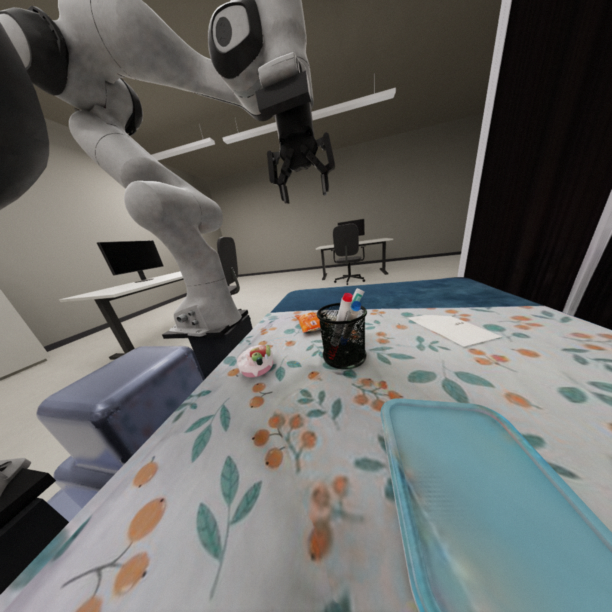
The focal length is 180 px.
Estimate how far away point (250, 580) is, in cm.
13.3
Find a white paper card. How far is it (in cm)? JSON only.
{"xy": [448, 323], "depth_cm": 41.9}
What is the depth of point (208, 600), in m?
0.13
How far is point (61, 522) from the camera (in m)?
0.21
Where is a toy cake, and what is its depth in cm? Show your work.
Pixel: (256, 363)
Edge pixels: (239, 369), (272, 353)
Span in the image = √((272 − 239)² + (369 − 353)²) = 37 px
Real span ≈ 6.7 cm
Distance from the camera = focal length × real span / span in the image = 180 × 6.7 / 37 = 32.6 cm
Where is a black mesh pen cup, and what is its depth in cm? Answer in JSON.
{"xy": [349, 352], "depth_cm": 31.5}
